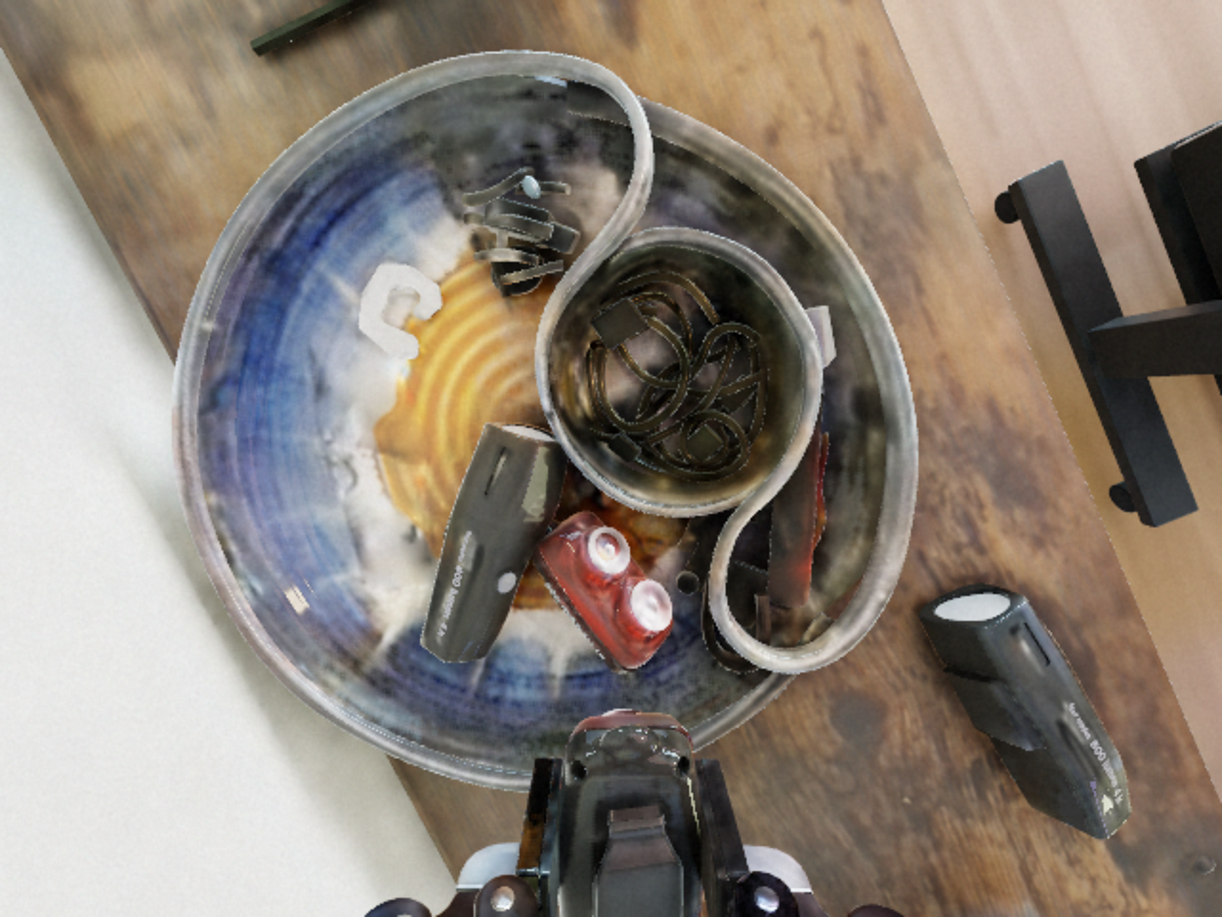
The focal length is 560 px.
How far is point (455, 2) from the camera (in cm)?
23.8
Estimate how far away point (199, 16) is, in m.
0.246
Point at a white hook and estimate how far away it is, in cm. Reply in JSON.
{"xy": [392, 342], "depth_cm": 24.0}
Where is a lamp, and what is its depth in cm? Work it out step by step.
Position in the image: (1033, 740)
Endpoints: (987, 736), (1080, 685)
Apparent span = sqrt((1080 - 987)^2 + (736 - 685)^2) = 106 px
True span ≈ 4.2 cm
Depth = focal length * true span / apparent span = 560 * 4.2 / 106 = 22.2 cm
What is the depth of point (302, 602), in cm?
24.3
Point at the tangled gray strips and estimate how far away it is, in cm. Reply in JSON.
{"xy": [539, 230], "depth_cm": 20.7}
